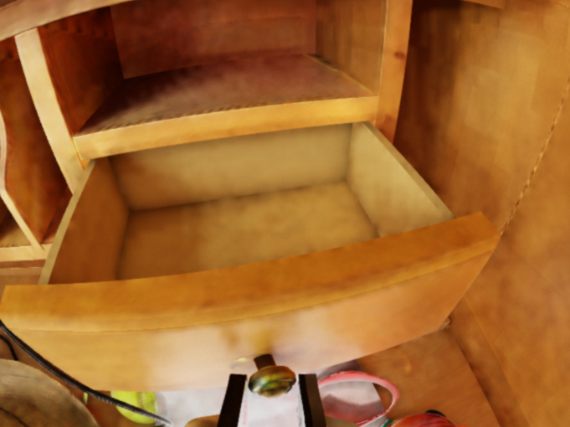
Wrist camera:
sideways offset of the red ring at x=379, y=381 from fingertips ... 0.094 metres to the right.
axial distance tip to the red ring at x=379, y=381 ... 0.120 metres.
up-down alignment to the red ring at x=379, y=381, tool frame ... 0.108 metres down.
